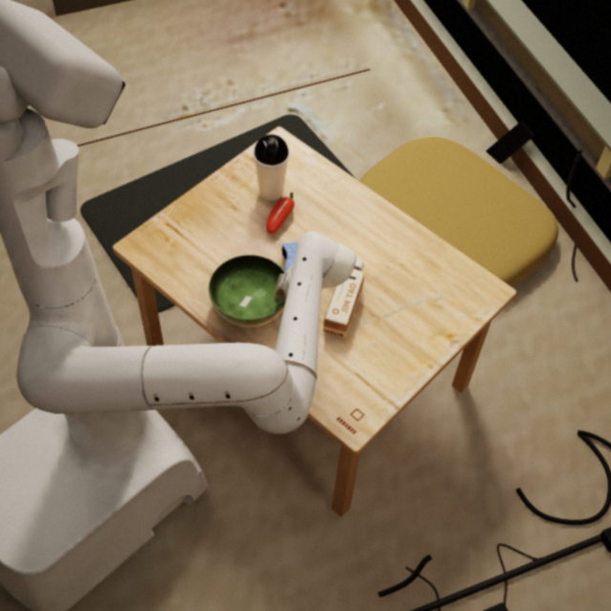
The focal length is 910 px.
Can you measure the white cup at (x=267, y=189) to the white brown container at (x=339, y=320)? From the white cup at (x=267, y=189) to the white brown container at (x=339, y=320) it is 44 cm.
Is it the red pepper at (x=272, y=222) or pixel (x=422, y=134) that's farther from the camera? Between the red pepper at (x=272, y=222) and pixel (x=422, y=134), the greater distance from the camera belongs to pixel (x=422, y=134).
Identify whichever of pixel (x=104, y=355) and the white brown container at (x=339, y=320) lies farther from the camera. Checking pixel (x=104, y=355) against the white brown container at (x=339, y=320), the farther from the camera turns out to be the white brown container at (x=339, y=320).
Between the red pepper at (x=272, y=222) and the green bowl at (x=240, y=295), how far is it? The estimated distance from the red pepper at (x=272, y=222) to the green bowl at (x=240, y=295) is 22 cm.
Next, the distance between pixel (x=104, y=355) and pixel (x=561, y=441). Pixel (x=104, y=355) and pixel (x=561, y=441) sit about 142 cm from each other.
Depth of the green bowl at (x=240, y=295) from the viewer? The distance from the camera to the green bowl at (x=240, y=295) is 217 cm.
